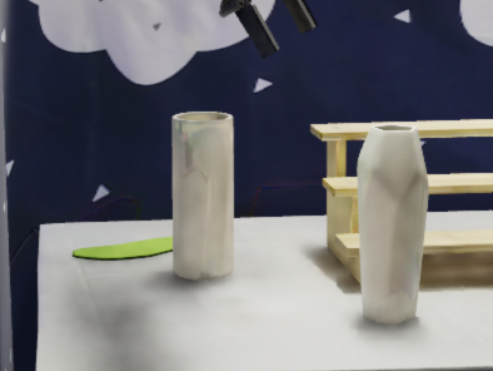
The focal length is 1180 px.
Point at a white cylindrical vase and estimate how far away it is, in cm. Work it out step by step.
Position in the image: (205, 153)
Edges: (203, 111), (203, 280)
Size in the image = 280 − 111 = 169 px
Actual size ≈ 21.4 cm
Depth = focal length × actual size / size in the image = 1180 × 21.4 / 169 = 149.4 cm
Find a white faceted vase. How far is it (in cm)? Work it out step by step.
Position in the image: (392, 219)
Edges: (391, 124), (396, 323)
Size in the image = √((396 − 391)² + (323 − 124)²) = 199 px
Actual size ≈ 22.0 cm
Depth = focal length × actual size / size in the image = 1180 × 22.0 / 199 = 130.5 cm
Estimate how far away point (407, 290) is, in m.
1.310
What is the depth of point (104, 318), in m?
1.350
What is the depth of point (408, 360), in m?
1.207
